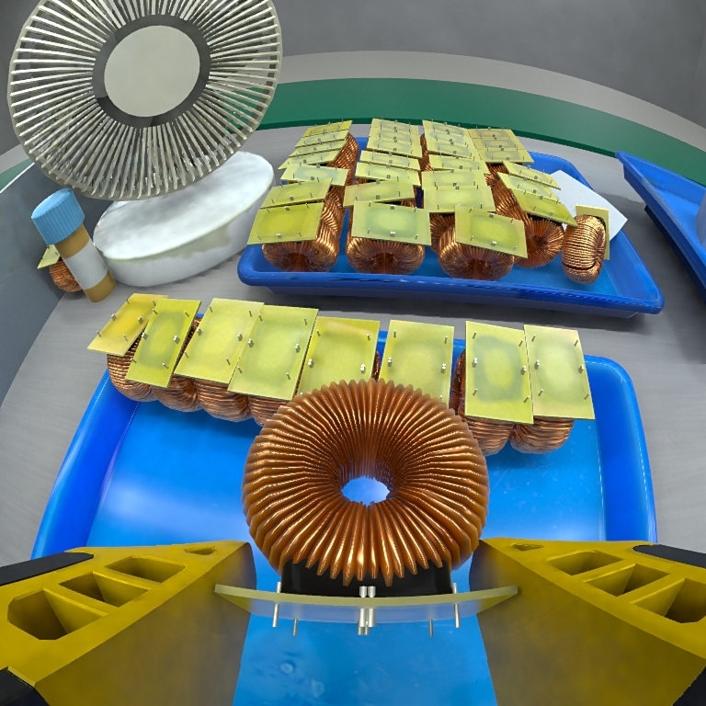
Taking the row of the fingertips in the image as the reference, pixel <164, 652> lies below it.
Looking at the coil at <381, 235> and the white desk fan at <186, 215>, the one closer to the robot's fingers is the coil.
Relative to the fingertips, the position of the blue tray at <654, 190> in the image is higher.
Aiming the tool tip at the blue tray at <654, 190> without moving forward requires 28.1 centimeters right and 17.8 centimeters up.
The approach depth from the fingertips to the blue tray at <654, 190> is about 18.5 centimeters.
